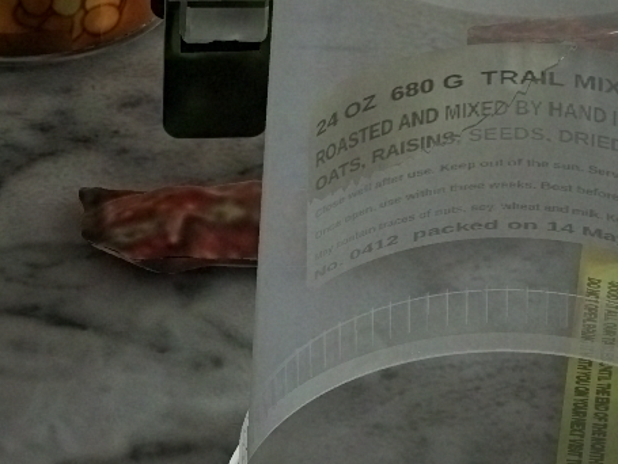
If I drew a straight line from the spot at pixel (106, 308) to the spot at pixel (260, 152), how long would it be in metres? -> 0.071m
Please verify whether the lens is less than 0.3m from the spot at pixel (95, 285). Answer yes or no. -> No
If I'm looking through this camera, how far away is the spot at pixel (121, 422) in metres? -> 0.647m
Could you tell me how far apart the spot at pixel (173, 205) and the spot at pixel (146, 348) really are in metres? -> 0.040m
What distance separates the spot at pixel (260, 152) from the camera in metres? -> 0.732m
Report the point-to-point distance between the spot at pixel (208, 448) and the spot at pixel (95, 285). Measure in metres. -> 0.062m
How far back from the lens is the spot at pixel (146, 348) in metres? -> 0.668m
